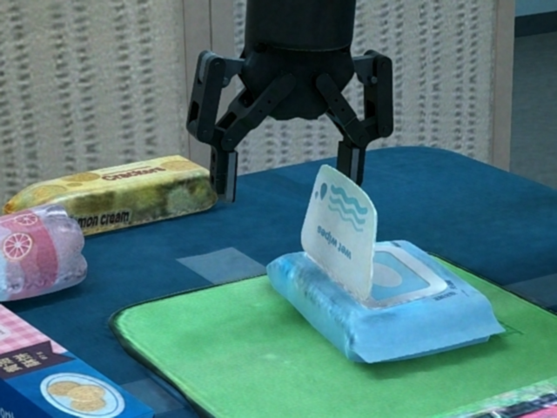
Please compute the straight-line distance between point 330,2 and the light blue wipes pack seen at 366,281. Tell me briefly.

About 0.19 m, straight-line.

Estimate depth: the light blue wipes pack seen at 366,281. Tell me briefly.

The camera is 0.97 m from the light blue wipes pack seen at 366,281.

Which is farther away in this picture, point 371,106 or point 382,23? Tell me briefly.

Point 382,23, I'd say.

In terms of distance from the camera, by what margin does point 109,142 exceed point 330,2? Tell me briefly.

About 0.70 m.

